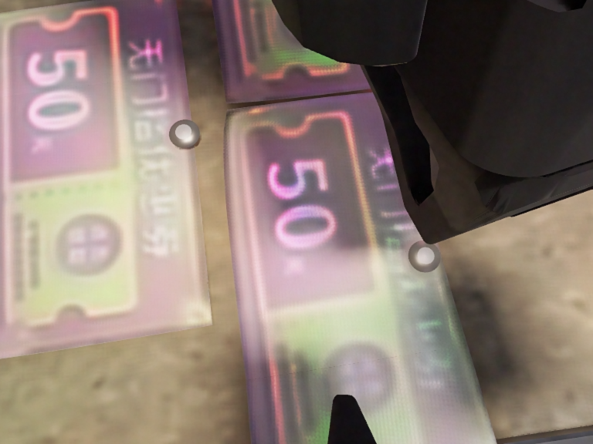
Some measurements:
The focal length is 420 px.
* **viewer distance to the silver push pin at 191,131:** 15 cm
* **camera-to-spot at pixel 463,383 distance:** 13 cm
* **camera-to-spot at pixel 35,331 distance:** 13 cm
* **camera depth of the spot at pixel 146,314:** 13 cm
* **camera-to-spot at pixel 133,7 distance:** 16 cm
